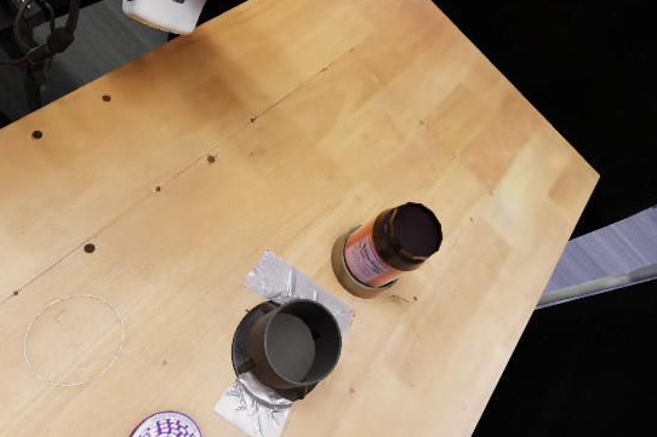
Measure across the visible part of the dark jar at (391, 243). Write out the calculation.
Actual size ≈ 6.8 cm
Opposite edges: (374, 217), (410, 271)
Size in pixels = √((410 − 374)² + (271 − 217)²) = 65 px
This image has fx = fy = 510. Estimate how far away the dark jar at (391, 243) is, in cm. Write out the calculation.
Depth = focal length × actual size / size in pixels = 510 × 6.8 / 65 = 53.4 cm
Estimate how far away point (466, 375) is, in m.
0.631
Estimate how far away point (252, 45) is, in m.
0.697
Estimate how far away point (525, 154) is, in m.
0.854
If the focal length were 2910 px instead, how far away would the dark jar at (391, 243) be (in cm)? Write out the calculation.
Depth = focal length × actual size / size in pixels = 2910 × 6.8 / 65 = 304.4 cm
